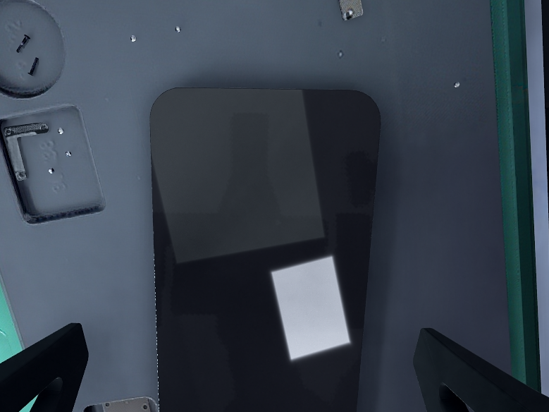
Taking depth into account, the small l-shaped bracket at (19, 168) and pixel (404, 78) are 5.4 inches apart.
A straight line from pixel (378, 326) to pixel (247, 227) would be 2.6 inches long.
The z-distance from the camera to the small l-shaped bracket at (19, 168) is 4.9 inches.
